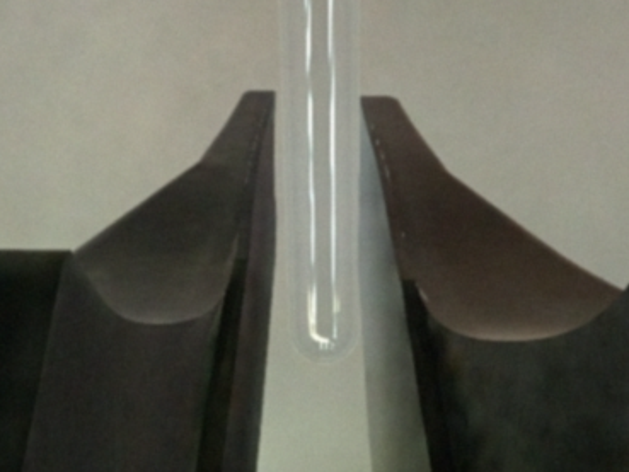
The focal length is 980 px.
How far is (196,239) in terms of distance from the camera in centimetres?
9.0

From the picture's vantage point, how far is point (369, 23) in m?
0.299

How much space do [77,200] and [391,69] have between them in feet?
0.349

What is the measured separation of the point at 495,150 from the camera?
1.005ft

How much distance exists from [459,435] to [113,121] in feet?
0.822

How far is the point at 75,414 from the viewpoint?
0.128 ft

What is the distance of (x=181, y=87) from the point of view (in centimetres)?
30.3

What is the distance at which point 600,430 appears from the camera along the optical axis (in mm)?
39

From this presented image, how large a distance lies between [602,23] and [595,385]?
280 mm

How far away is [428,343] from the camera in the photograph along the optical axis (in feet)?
0.254

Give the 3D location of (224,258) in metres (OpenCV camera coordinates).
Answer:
(-0.008, 0.002, 0.086)

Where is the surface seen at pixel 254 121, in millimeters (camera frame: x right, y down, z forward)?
(-8, -15, 126)

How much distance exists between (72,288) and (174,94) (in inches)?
10.75

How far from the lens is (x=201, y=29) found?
30.0 cm

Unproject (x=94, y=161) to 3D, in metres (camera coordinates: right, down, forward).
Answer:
(-0.069, -0.024, 0.308)

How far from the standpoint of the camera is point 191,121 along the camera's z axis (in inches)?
12.01
